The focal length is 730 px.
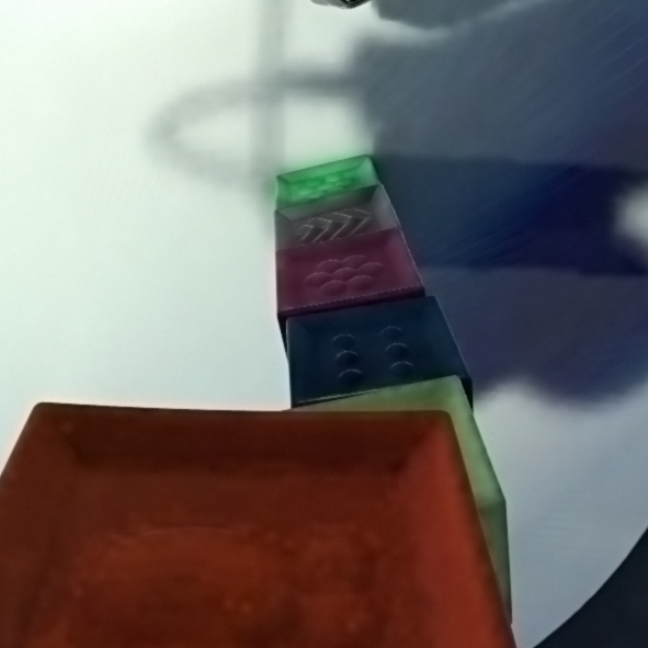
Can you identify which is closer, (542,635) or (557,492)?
(557,492)

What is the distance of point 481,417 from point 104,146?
30.4 centimetres

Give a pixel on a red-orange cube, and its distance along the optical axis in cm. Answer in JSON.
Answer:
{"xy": [201, 645], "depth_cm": 6.3}

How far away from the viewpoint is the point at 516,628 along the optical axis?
63.5 centimetres

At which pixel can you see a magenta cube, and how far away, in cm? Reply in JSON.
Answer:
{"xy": [377, 280], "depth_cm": 27.2}

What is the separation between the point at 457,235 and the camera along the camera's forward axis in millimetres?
424

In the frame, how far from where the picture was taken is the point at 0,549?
0.226 ft

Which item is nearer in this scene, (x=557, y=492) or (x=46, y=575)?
(x=46, y=575)

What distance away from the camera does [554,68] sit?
376 millimetres

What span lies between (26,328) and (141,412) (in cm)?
38.4

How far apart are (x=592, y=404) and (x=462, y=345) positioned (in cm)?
11.9

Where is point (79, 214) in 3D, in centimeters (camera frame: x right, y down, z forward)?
(-14.1, -6.1, 40.0)

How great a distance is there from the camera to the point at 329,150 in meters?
0.39

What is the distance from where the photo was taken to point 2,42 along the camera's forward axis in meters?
0.35

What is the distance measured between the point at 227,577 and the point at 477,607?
24 millimetres

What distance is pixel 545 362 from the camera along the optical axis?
1.564 feet

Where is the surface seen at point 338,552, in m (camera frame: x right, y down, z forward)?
(0.002, 0.024, 0.074)

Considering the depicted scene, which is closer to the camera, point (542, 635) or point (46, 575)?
point (46, 575)

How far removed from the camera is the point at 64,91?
1.192 feet
